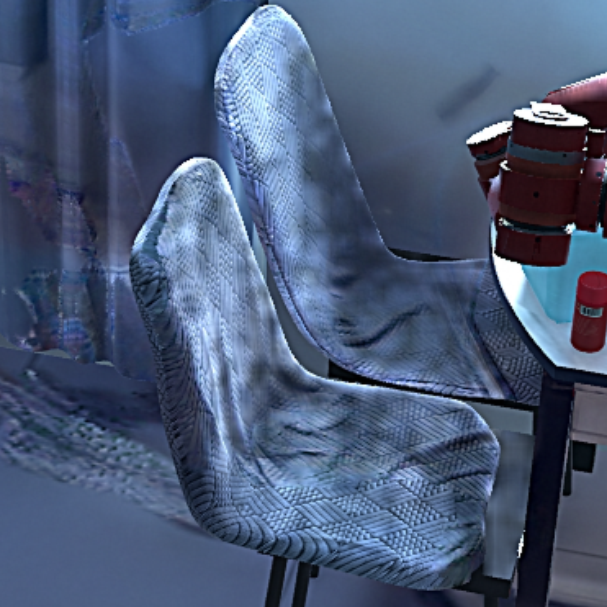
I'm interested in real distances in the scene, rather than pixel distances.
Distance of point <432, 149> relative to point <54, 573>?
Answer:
About 0.9 meters.
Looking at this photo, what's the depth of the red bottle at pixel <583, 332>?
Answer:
3.3 meters.
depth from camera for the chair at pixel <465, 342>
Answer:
Roughly 3.8 meters.
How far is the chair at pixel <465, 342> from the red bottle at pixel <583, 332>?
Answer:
Somewhere around 0.5 meters.
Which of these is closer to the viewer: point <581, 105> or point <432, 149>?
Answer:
Point <581, 105>, it seems.
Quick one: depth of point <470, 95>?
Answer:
Its depth is about 4.1 meters.
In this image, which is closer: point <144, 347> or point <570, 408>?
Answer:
Point <570, 408> sits closer.
